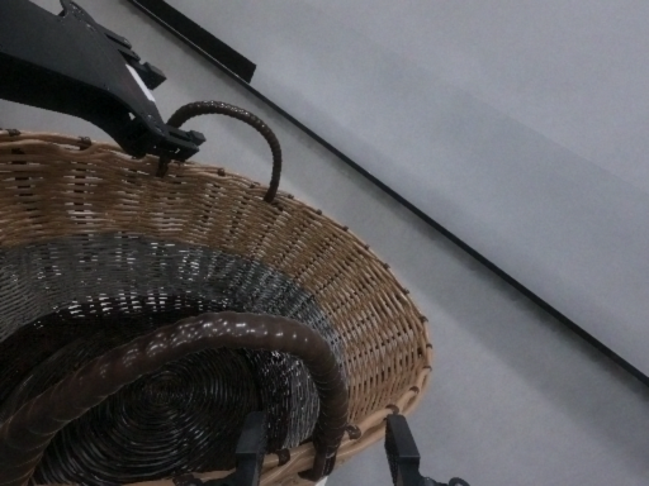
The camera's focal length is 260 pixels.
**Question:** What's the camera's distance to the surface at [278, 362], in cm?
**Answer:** 44.0

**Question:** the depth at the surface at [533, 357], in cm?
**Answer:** 46.5

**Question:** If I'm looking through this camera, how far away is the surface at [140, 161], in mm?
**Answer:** 265

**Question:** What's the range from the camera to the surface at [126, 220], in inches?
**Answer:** 12.3

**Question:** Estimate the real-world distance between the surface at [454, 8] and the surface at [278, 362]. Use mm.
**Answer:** 668

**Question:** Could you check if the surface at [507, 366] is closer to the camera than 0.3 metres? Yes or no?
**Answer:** No

